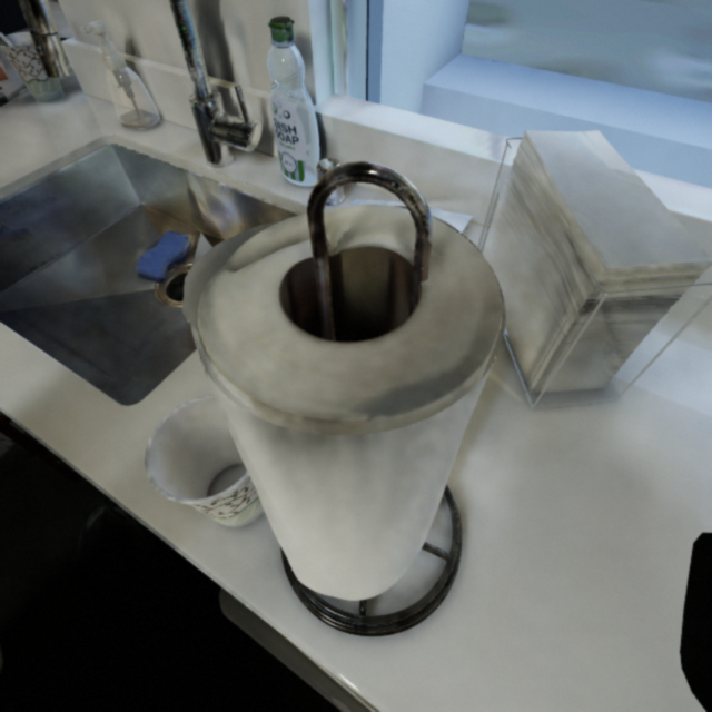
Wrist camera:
Please tell me the depth of the dish soap bottle at (x=292, y=99) as seen from the camera. Give it in m. Just the number.
Answer: 0.627
How much distance separates the camera from the clear napkin holder at (x=574, y=365)? Give it in m. Just the number.
Answer: 0.406
Estimate the extra distance from the camera to the chrome tap at (x=220, y=124) compared with the black wire paper towel holder at (x=385, y=177). Give it in m. Just the number.
Answer: 0.605
